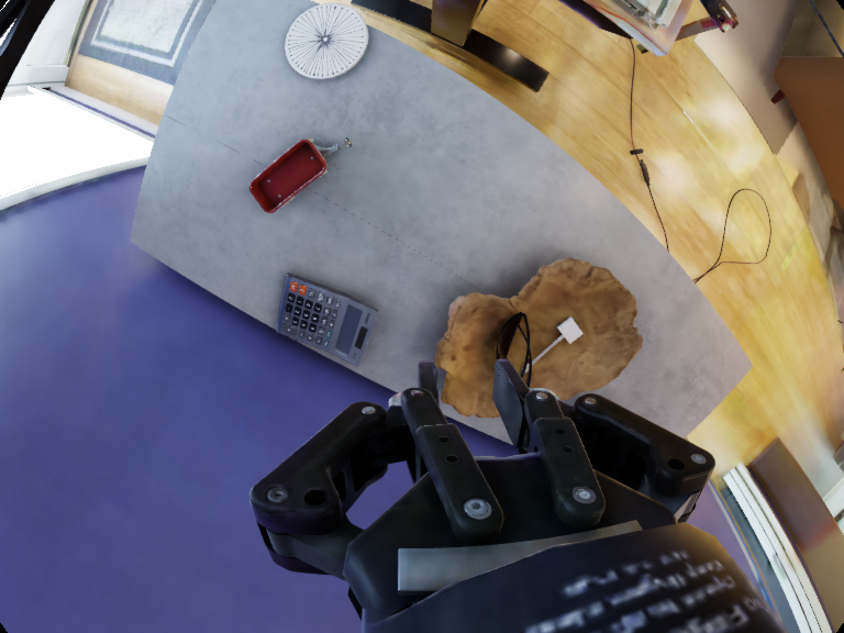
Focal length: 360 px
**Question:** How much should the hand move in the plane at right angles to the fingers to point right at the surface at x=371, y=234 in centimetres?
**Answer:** Left: 7.2 centimeters, up: 6.0 centimeters

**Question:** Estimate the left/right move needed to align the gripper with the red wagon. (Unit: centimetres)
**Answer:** Left: 14.4 centimeters

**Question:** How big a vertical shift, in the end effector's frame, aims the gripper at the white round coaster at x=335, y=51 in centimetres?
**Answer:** Up: 29.3 centimeters

